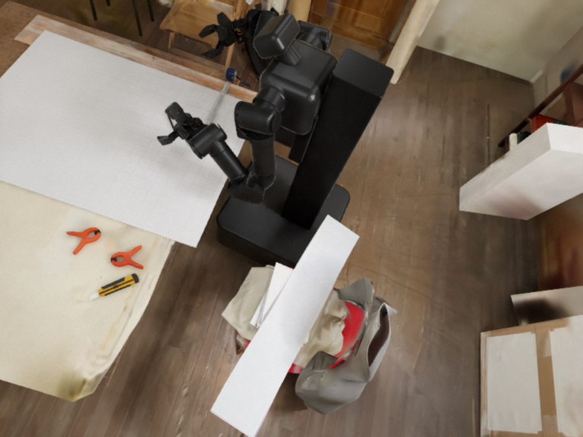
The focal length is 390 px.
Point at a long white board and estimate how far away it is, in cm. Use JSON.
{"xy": [263, 377], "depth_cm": 157.0}
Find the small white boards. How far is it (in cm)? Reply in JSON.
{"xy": [275, 287], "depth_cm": 171.6}
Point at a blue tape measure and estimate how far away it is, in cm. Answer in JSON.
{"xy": [229, 77], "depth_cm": 191.6}
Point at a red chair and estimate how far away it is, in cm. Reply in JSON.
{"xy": [351, 312], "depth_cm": 168.4}
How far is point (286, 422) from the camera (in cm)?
198.4
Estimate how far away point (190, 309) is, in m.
2.141
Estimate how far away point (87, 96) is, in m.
1.756
